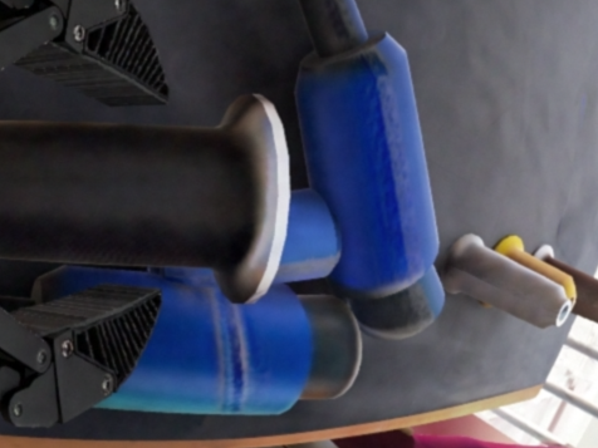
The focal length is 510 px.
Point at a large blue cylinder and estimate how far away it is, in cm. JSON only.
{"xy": [380, 212], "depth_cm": 28.4}
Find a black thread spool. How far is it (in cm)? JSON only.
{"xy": [78, 211], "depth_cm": 13.9}
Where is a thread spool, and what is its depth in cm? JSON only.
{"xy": [504, 282], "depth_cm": 41.3}
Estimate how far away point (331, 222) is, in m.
0.283
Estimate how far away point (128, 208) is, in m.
0.147
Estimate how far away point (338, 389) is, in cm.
29.8
